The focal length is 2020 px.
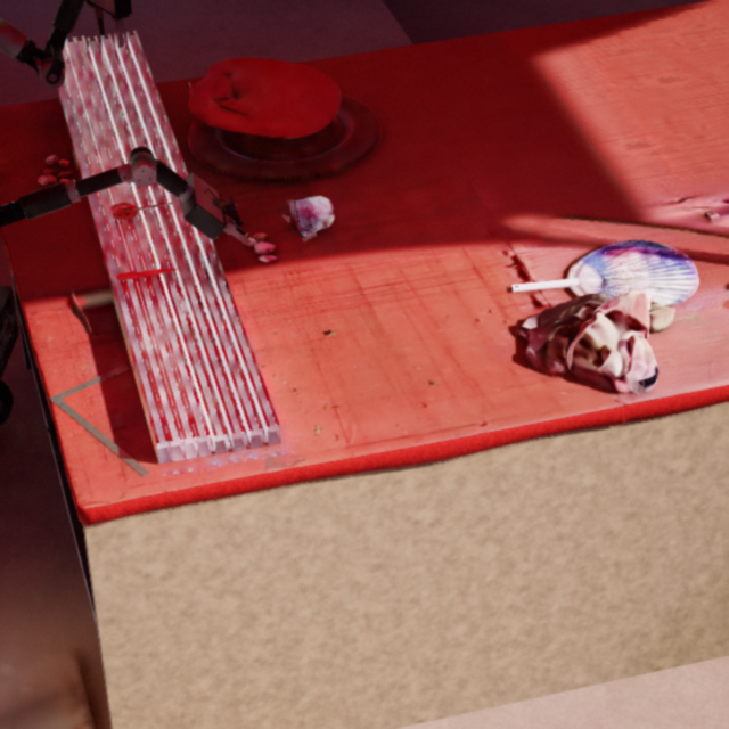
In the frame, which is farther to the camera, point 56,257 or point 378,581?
point 56,257

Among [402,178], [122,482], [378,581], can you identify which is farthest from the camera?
[402,178]

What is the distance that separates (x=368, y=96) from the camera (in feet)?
16.51

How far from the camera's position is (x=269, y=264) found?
4.38 metres

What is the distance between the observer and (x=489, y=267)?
434.0 cm

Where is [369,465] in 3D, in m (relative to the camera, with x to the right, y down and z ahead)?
(0.010, 0.190, 3.805)

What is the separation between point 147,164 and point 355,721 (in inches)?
48.48

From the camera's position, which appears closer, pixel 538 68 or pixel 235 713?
pixel 235 713

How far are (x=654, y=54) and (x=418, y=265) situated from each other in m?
1.19

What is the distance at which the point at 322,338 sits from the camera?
13.545 feet

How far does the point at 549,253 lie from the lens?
4375 mm

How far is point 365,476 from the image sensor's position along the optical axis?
151.15 inches

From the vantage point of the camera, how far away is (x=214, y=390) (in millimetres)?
3966

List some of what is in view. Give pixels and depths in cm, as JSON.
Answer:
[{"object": "long ribbed slab", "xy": [166, 399], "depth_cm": 390.2}]

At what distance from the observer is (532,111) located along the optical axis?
493.2 centimetres

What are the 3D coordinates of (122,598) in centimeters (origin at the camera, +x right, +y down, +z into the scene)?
(-46.1, 44.6, 384.1)

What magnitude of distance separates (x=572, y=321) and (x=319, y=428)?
0.57m

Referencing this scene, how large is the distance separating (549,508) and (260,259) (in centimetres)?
87.1
